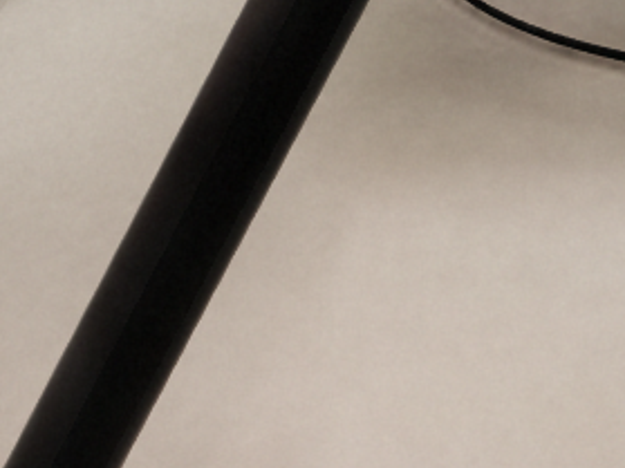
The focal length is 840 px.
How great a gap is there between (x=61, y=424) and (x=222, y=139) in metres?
0.040

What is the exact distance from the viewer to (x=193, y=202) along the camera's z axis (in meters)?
0.101

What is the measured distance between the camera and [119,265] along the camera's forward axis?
0.105 meters

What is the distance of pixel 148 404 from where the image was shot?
0.360 feet

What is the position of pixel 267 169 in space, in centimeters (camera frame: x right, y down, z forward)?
(-0.5, -0.8, 10.3)

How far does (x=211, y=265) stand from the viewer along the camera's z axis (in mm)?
104

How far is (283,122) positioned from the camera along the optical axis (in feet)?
0.330

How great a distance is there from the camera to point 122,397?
0.349 feet

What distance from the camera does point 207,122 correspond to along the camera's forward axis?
10.0cm

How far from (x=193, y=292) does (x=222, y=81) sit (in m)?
0.026

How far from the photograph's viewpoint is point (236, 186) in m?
0.101

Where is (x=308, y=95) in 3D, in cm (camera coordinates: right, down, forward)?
(-0.1, -1.7, 10.1)

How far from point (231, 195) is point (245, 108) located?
0.011 metres

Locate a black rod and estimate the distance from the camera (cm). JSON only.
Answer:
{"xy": [142, 319], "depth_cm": 10.4}
